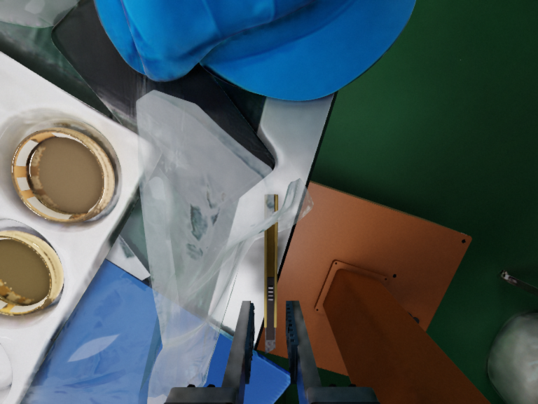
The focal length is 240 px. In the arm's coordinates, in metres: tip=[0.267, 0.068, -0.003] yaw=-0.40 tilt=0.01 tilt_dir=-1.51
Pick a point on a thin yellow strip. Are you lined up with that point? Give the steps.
Thin yellow strip: at (269, 303)
Going straight down, the gripper lands at: (270, 295)
Gap right in the picture ≈ -0.001 m
Gap up in the picture ≈ -0.008 m
Picture right, in the arm's axes = (cos(yaw), sin(yaw)) = (cos(-0.40), sin(-0.40)) = (0.921, -0.389)
Picture up, in the arm's axes = (-sin(yaw), cos(yaw)) = (0.389, 0.921)
Move = gap right · picture right + gap up · picture up = -0.001 · (0.921, -0.389) + (-0.008) · (0.389, 0.921) = (-0.004, -0.007) m
Target = tip + move = (0.267, 0.068) + (-0.004, -0.007) = (0.263, 0.061) m
Length of the move = √((-0.004)² + (-0.007)²) = 0.008 m
Lined up (within 0.02 m)? 0.008 < 0.02, so yes
